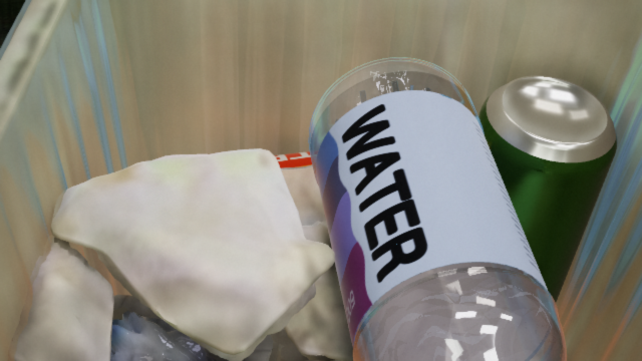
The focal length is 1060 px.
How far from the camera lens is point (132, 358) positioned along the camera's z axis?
33.7 centimetres

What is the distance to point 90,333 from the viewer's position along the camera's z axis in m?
0.321

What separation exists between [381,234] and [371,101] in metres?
0.063

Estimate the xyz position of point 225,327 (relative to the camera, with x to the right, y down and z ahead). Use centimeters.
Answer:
(-2.8, 4.3, 30.9)

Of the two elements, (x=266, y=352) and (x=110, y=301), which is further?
(x=266, y=352)

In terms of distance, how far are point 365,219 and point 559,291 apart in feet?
0.464

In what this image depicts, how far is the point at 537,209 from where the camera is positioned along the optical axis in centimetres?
40.0

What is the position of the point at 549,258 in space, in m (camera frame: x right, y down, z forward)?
(0.091, 0.031, 0.419)

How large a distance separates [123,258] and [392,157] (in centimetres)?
9.4

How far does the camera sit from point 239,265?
320mm

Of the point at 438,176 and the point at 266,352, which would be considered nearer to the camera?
the point at 438,176

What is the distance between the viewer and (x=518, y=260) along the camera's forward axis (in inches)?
12.62

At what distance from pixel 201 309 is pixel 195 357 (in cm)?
3.1

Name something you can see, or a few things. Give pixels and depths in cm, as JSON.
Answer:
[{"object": "crumpled white paper", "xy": [193, 227], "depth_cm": 32.9}, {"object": "bottle", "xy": [464, 241], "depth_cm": 31.8}]

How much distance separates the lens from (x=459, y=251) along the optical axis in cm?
31.5

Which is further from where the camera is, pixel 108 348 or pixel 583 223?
pixel 583 223

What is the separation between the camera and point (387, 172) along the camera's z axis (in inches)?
13.65

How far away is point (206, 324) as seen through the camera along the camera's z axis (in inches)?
12.25
